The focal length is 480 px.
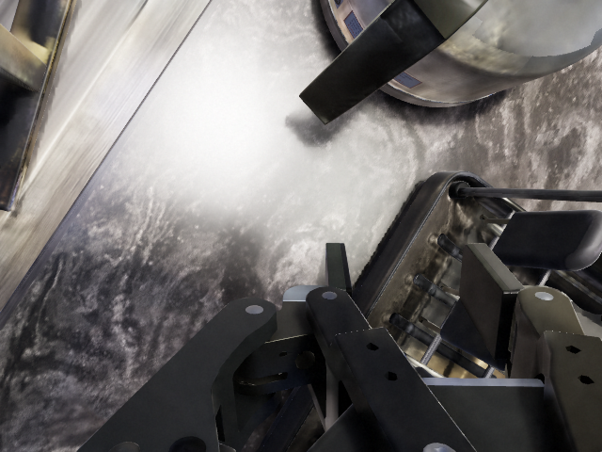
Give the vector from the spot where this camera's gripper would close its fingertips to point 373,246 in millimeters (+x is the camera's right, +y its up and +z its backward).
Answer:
(16, 0, -166)

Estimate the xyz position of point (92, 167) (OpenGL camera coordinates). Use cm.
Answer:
(-48.2, 13.6, -110.4)

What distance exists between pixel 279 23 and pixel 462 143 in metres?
0.15

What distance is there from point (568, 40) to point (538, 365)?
0.19 metres

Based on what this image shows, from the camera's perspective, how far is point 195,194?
0.31m

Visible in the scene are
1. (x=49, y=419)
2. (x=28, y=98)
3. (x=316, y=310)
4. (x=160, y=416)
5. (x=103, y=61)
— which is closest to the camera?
(x=160, y=416)

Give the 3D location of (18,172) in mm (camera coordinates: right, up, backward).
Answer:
(-585, 110, -988)

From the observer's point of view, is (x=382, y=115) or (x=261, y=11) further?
(x=382, y=115)

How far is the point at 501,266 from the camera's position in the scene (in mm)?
142

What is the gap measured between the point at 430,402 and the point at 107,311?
265mm

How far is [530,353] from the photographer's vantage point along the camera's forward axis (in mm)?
104

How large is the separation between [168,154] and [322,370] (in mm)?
217

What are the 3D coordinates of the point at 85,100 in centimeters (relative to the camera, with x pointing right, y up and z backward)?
(-49.3, 28.7, -109.0)

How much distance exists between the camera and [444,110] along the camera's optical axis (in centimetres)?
33.9

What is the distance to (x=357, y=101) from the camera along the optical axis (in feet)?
0.76

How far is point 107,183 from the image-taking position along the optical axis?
0.968ft

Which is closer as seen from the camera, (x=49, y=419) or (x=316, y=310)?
(x=316, y=310)

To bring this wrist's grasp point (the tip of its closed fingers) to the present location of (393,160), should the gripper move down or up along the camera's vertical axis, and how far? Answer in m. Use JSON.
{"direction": "up", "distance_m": 0.060}

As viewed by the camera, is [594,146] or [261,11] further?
[594,146]

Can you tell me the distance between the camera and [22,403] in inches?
11.54

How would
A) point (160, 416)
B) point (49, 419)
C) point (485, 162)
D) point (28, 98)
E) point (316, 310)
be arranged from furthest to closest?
point (28, 98) → point (485, 162) → point (49, 419) → point (316, 310) → point (160, 416)

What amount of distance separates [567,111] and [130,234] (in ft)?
1.07

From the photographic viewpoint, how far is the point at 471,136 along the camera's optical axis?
344 mm

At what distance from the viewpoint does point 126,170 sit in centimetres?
29.7

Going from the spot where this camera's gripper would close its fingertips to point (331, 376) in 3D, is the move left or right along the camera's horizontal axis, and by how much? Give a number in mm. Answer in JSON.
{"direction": "left", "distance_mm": 29}

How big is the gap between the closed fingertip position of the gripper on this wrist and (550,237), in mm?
73

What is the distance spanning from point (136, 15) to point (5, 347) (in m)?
1.00
